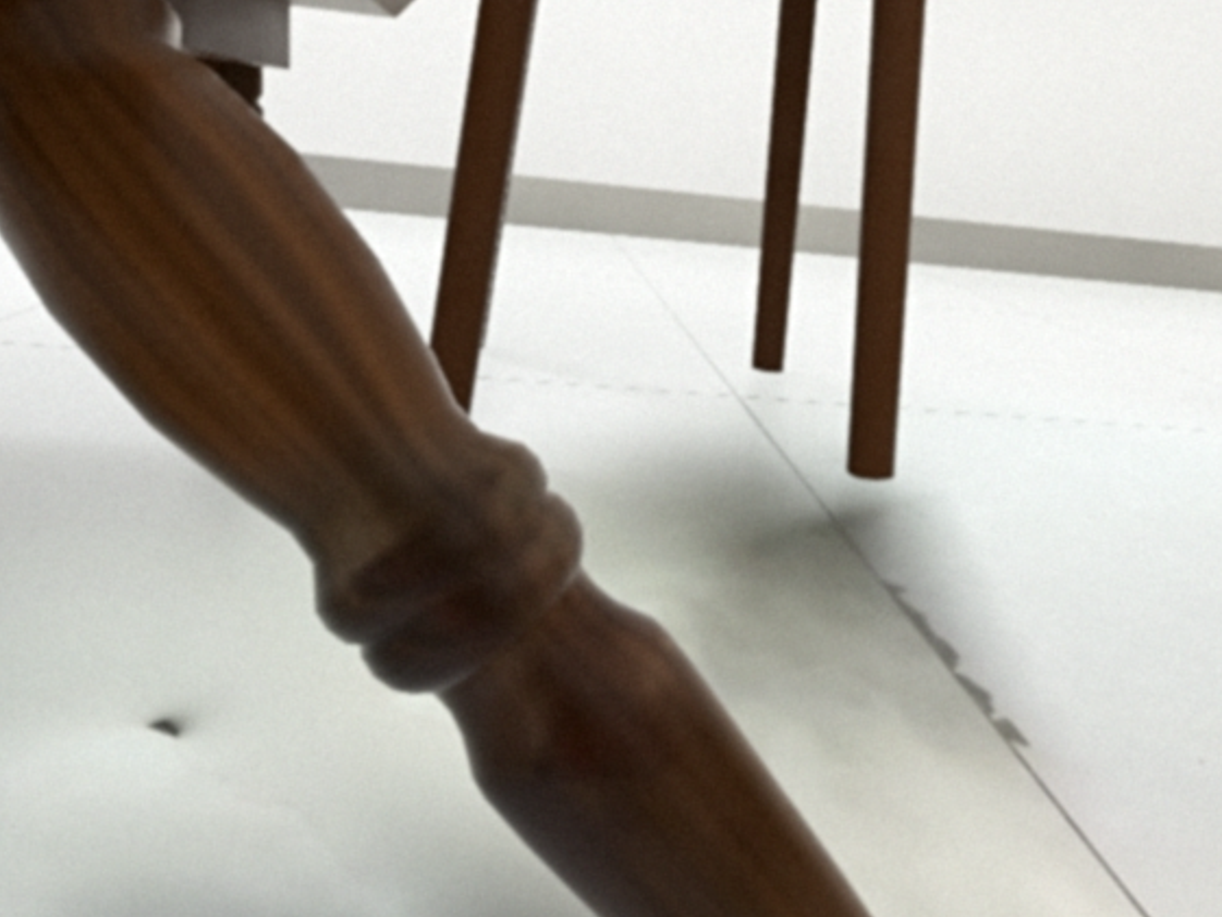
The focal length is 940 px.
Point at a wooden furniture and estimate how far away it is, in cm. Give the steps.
Location: (671, 798)
Edge pixels: (200, 465), (398, 294)
Apparent size = √((398 − 200)² + (465 − 294)²) = 262 px
Real size ≈ 4.5 cm
Depth = focal length × real size ÷ apparent size = 940 × 4.5 ÷ 262 = 16.1 cm
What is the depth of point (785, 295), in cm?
84.3
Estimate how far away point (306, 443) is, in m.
0.156
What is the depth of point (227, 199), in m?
0.151
